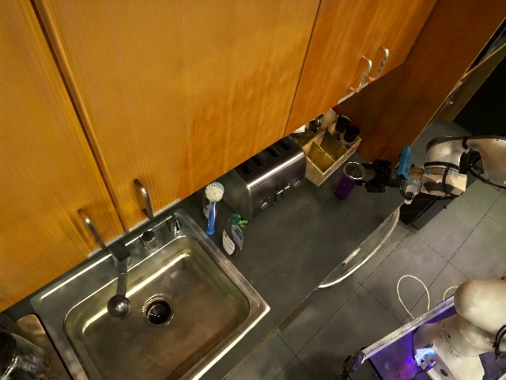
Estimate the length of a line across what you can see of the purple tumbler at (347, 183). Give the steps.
Real span: about 16.6 cm
Edges: (340, 199), (358, 163)
Span in pixels = sqrt((358 - 340)^2 + (199 - 163)^2) = 40 px
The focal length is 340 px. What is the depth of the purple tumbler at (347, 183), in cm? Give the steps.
Distance from the camera = focal length * real span / span in pixels = 340 * 16.6 / 40 = 141.1 cm
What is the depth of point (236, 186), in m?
1.15
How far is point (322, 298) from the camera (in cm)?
201.3
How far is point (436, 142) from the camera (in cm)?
104.8
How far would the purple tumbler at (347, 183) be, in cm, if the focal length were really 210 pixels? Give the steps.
Distance from the camera = focal length * real span / span in pixels = 210 * 16.6 / 40 = 87.2 cm
